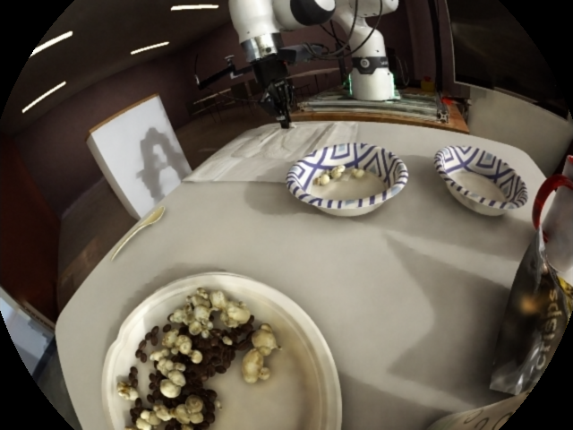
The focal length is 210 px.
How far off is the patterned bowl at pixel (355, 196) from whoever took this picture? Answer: Around 25.0 cm.
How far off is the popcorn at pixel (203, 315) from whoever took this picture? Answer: Around 15.3 cm.
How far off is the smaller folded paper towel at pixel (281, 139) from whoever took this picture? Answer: Around 44.6 cm.
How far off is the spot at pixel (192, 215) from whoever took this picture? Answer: Around 30.6 cm.
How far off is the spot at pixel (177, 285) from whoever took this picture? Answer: Around 17.7 cm.
